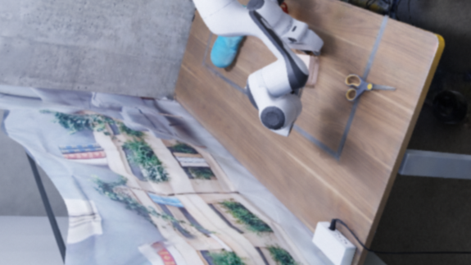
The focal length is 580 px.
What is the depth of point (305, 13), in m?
2.073
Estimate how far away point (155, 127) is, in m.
2.474
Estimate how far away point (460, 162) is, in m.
1.755
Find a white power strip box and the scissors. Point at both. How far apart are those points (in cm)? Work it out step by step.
White power strip box: pixel (337, 242), depth ≈ 170.3 cm
Scissors: pixel (363, 85), depth ≈ 174.6 cm
Difference across the image ≈ 46.9 cm
Depth difference = 174.6 - 170.3 = 4.3 cm
Distance = √(difference across the image² + depth difference²) = √(46.9² + 4.3²) = 47.1 cm
